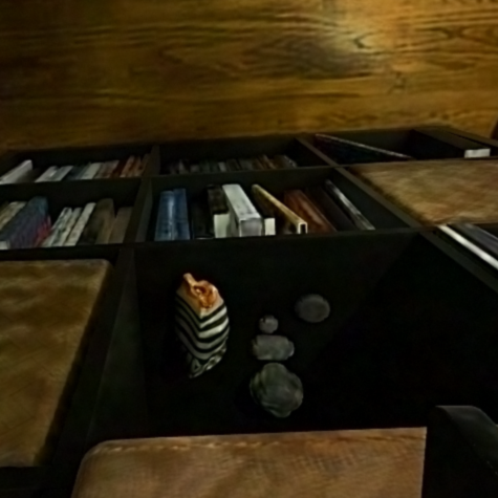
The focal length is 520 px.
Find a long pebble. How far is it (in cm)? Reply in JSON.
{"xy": [275, 347], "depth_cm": 63.2}
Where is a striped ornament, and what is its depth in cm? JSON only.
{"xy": [206, 351], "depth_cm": 58.4}
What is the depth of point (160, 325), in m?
0.64
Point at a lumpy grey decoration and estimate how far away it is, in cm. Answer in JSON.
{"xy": [267, 385], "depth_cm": 61.6}
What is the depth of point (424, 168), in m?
0.90
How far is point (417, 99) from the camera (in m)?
1.31
